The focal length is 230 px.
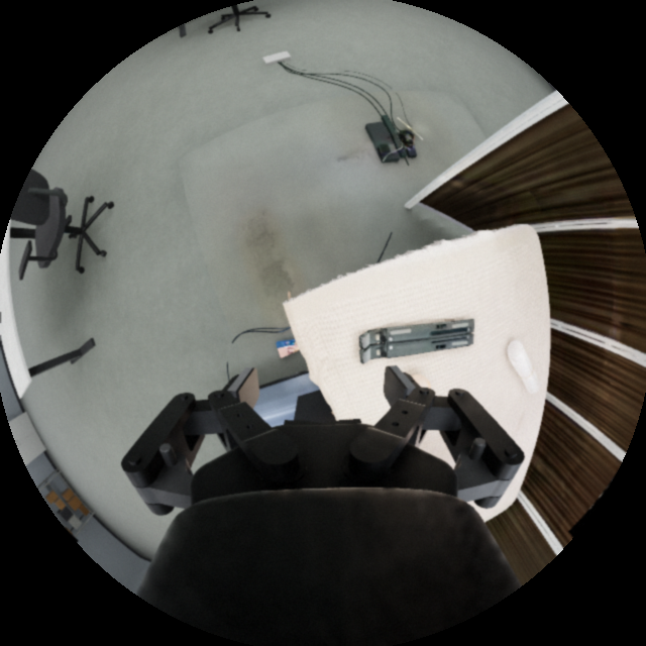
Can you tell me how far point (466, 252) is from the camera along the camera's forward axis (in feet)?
1.387

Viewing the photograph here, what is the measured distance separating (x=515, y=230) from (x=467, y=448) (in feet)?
2.091

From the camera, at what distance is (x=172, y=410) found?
0.081m

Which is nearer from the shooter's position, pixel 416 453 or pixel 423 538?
pixel 423 538

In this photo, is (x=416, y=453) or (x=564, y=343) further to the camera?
(x=564, y=343)

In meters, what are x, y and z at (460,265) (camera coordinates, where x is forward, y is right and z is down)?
(0.428, 0.304, -0.126)

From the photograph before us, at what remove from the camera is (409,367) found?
1.524ft

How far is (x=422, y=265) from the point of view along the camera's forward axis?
427mm

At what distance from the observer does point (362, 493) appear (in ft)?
0.082

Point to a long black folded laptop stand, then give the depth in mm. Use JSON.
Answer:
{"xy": [393, 347], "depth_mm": 440}

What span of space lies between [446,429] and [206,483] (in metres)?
0.107

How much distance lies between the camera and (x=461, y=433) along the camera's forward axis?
77 millimetres

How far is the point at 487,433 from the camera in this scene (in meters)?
0.062

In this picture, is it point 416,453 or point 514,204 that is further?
point 514,204

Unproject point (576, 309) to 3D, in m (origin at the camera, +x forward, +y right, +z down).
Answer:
(0.535, 1.096, -0.059)

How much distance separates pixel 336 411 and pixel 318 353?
14.3cm

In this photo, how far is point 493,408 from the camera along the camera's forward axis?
49.7 cm
